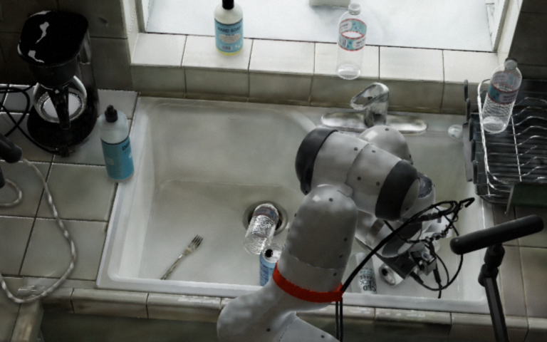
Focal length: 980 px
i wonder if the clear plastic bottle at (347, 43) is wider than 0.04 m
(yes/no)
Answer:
Yes
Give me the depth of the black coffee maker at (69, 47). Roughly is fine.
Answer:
2.1 m
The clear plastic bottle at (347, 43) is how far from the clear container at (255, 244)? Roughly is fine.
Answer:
0.5 m
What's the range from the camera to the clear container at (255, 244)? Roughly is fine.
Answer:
2.3 m
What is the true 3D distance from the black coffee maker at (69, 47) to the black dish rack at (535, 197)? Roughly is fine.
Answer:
1.0 m
